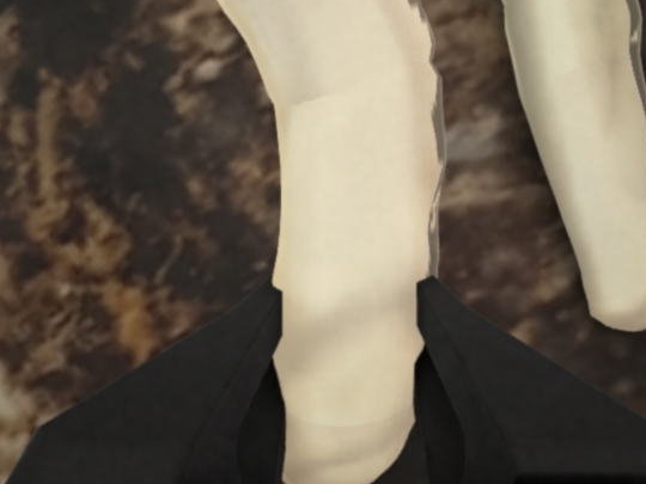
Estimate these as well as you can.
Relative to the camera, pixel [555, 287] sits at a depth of 0.18 m.
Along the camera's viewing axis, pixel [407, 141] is 0.10 m out.
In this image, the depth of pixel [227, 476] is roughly 0.07 m.
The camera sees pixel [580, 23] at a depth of 0.15 m.
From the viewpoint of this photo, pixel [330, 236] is 0.10 m away.
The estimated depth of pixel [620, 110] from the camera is 0.15 m.
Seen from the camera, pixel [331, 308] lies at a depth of 0.10 m.
